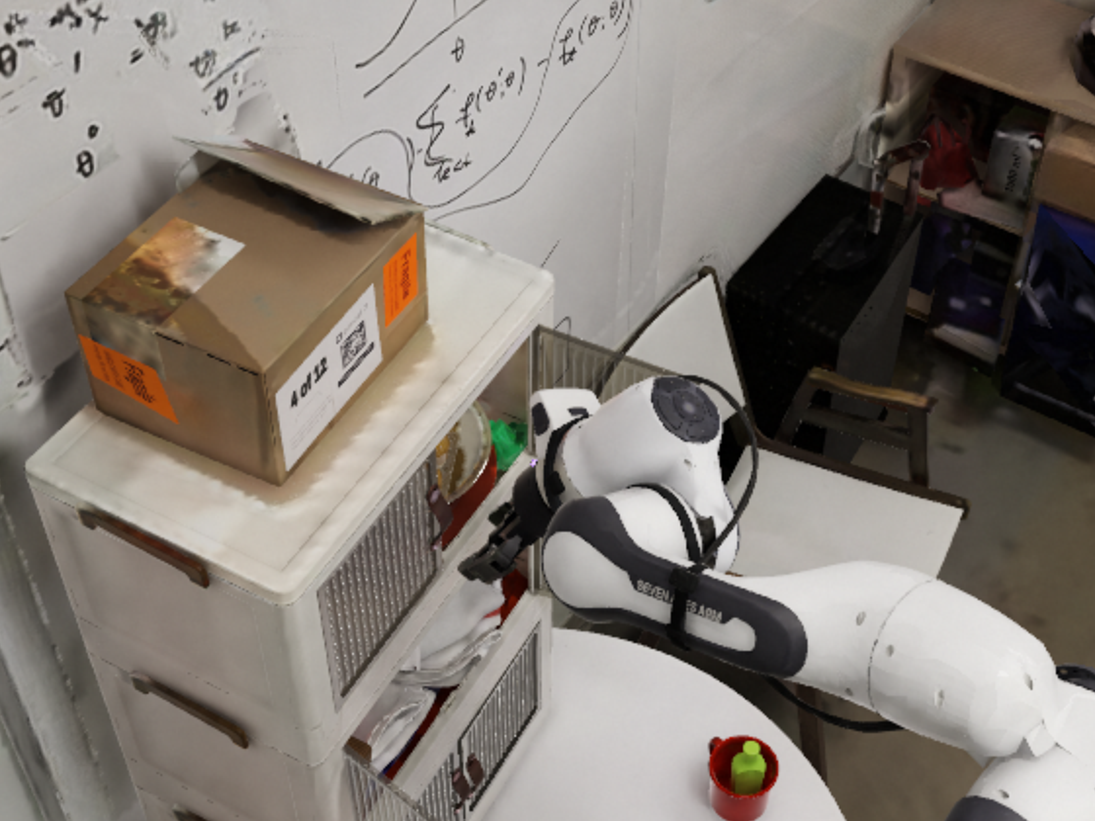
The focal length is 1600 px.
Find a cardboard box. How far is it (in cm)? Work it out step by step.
Location: (331, 284)
Endpoints: (187, 449), (306, 160)
Apparent span = sqrt((306 - 187)**2 + (449 - 160)**2) = 313 px
Physical span ~ 29.1 cm
Depth = focal length * physical span / apparent span = 1600 * 29.1 / 313 = 148.8 cm
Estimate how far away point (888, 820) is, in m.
2.947
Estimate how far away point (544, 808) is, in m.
2.130
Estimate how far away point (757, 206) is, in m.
3.084
